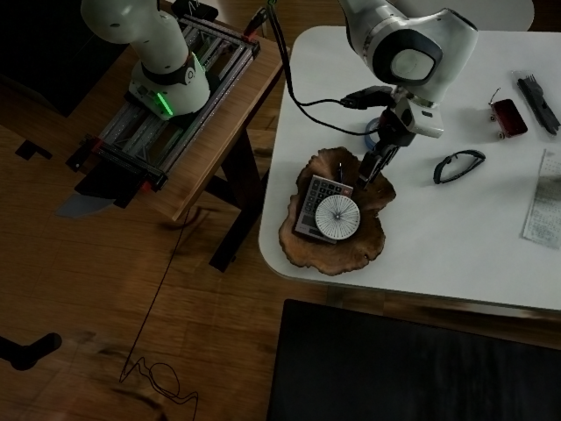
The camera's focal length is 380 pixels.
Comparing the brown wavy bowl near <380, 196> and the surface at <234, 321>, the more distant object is the surface at <234, 321>.
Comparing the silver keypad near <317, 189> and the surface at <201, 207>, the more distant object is the surface at <201, 207>.
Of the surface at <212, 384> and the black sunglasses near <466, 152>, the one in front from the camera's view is the black sunglasses near <466, 152>.
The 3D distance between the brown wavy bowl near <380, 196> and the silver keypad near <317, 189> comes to 14.9 cm.
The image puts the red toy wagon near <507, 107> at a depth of 96.4 cm.
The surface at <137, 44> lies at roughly 77.0 cm from the camera.
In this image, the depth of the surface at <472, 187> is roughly 92.8 cm.
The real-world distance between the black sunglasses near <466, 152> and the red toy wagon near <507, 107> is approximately 15.7 cm.
